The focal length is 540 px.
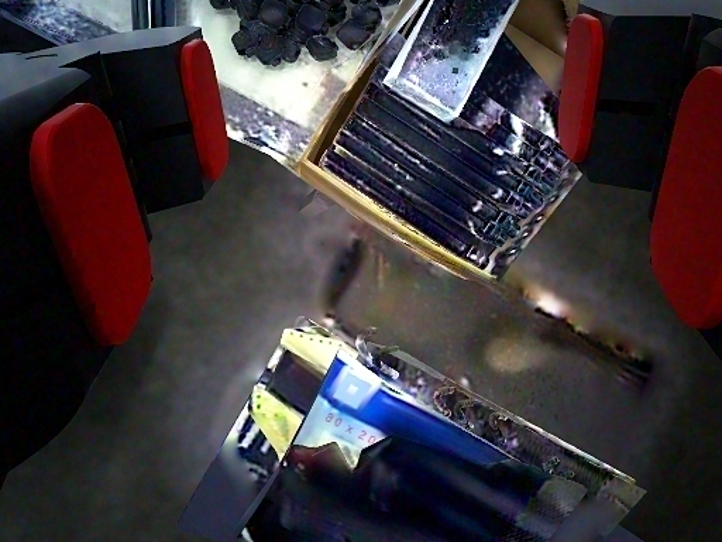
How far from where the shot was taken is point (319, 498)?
1.897 ft

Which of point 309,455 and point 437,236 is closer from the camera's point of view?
point 437,236

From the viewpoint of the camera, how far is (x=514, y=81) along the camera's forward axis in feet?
2.007

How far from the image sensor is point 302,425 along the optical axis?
23.40 inches

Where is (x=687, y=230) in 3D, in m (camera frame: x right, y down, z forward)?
(0.048, -0.006, 0.079)

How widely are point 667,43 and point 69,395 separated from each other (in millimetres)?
128

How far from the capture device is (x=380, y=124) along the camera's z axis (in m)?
0.522

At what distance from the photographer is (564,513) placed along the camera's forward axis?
668 mm

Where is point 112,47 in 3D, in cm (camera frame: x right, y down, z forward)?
(-5.8, -5.2, 12.5)

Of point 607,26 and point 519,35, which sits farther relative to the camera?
point 519,35

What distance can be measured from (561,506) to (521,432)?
0.325 feet

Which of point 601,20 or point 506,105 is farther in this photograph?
point 506,105

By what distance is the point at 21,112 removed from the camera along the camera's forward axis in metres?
0.068

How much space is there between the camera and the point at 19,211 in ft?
0.207

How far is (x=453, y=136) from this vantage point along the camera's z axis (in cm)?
54.1

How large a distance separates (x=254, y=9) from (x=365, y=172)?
21.1 cm

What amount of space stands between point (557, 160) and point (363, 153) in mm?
219
